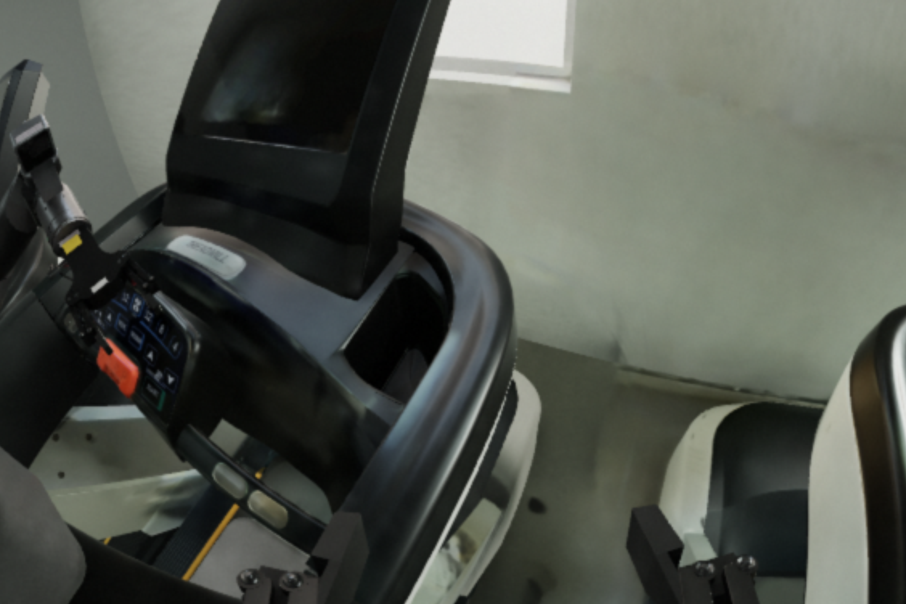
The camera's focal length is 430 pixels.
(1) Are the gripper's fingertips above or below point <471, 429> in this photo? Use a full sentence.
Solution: In the photo, the gripper's fingertips are below point <471, 429>.
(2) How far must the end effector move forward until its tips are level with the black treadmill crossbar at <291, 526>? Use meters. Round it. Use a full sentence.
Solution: Measured along the approach axis, the fingertips are short of the black treadmill crossbar at <291, 526> by 0.23 m.
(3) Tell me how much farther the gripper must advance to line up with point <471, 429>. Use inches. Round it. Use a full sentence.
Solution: The approach depth from the fingertips to point <471, 429> is about 12 in.
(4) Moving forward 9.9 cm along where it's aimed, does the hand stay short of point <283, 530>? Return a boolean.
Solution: True
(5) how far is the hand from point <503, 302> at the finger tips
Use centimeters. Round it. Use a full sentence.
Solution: The Euclidean distance from the gripper fingertips to point <503, 302> is 42 cm.
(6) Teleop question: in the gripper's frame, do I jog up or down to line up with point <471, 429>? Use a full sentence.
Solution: In the gripper frame, the vertical direction toward point <471, 429> is down.
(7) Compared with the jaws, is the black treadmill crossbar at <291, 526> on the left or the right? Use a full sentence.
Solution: Measured against the claw, the black treadmill crossbar at <291, 526> lies left.
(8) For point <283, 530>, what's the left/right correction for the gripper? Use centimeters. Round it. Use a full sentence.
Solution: The off-center distance of point <283, 530> from the gripper centerline is 21 cm left.
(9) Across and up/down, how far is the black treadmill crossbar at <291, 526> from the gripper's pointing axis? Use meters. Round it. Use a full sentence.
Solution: To line the gripper up with the black treadmill crossbar at <291, 526> in its own frame, it should move 0.20 m left and 0.22 m down.
